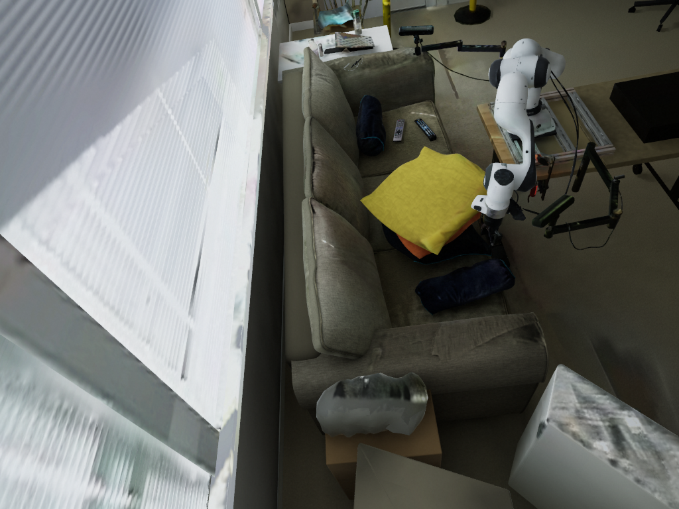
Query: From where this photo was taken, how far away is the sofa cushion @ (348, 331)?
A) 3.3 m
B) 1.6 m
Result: B)
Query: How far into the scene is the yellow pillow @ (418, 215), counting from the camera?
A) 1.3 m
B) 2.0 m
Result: B)
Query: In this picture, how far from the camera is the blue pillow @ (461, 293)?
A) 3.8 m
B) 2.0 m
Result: B)
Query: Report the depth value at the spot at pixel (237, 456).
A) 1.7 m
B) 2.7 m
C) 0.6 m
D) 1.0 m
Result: A)
